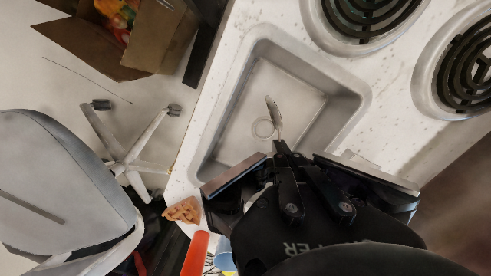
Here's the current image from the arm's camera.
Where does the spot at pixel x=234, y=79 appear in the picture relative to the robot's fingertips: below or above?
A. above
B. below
A. above
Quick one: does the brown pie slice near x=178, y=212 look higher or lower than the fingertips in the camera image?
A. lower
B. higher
A. lower
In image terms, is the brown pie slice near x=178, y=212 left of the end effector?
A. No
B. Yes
B. Yes
